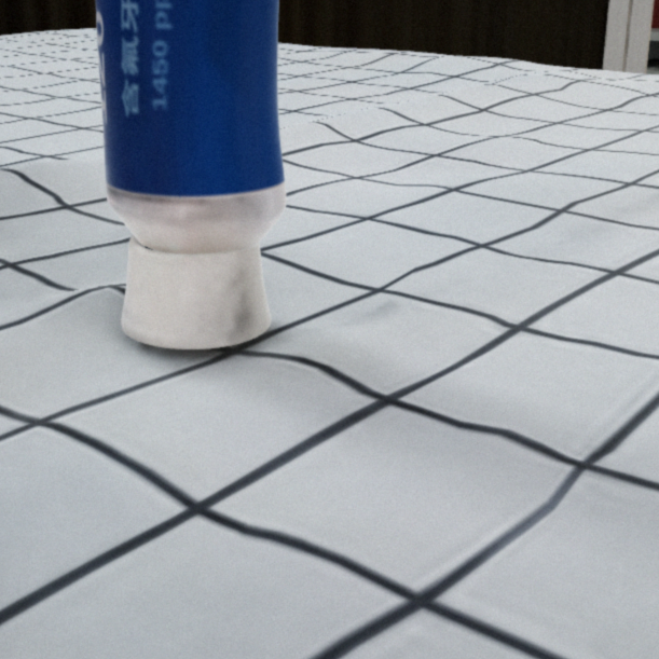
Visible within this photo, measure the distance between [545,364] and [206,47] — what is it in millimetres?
87

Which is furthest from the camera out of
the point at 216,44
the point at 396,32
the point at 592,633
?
the point at 396,32

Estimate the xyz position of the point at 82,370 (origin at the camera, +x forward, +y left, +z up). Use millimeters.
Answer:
(202, 47, -8)

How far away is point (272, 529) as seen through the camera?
151mm

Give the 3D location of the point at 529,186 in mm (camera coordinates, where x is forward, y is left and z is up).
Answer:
(347, -64, 46)

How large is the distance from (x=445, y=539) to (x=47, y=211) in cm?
19.9

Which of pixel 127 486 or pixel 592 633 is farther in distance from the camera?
pixel 127 486

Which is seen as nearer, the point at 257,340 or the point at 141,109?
the point at 141,109

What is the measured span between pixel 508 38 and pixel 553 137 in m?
0.69

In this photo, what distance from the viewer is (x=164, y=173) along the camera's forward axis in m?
0.20

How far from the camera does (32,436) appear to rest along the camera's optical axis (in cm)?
17.3

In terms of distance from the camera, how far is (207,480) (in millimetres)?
164

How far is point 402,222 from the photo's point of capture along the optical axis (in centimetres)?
30.1

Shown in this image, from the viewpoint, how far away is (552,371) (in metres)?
0.20

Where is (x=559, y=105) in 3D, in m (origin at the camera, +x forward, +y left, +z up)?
(0.507, -0.108, 0.106)

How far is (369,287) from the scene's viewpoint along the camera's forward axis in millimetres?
250

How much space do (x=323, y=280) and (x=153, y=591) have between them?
0.419 feet

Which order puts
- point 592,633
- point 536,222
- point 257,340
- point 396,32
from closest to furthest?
point 592,633, point 257,340, point 536,222, point 396,32

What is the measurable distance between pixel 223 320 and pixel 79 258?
0.241 feet

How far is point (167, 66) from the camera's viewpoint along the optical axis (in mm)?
190

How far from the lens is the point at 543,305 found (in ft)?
0.78

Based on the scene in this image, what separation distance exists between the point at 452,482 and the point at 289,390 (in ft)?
0.13

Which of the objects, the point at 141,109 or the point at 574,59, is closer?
the point at 141,109
